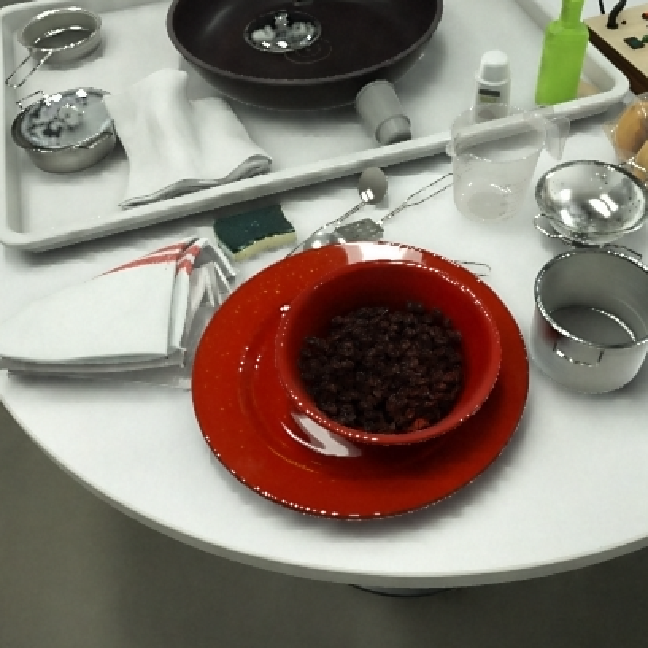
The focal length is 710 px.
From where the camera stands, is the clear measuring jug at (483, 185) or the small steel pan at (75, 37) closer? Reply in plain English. From the camera's viewpoint, the closer of the clear measuring jug at (483, 185) and the small steel pan at (75, 37) is the clear measuring jug.
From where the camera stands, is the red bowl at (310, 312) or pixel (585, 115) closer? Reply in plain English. From the camera's viewpoint, the closer of the red bowl at (310, 312) and pixel (585, 115) is the red bowl at (310, 312).
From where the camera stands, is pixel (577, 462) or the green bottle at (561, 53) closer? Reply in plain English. From the camera's viewpoint, the closer of pixel (577, 462) and the green bottle at (561, 53) is pixel (577, 462).
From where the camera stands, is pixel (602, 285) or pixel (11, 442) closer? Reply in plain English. From the camera's viewpoint, the closer of pixel (602, 285) and pixel (11, 442) is pixel (602, 285).
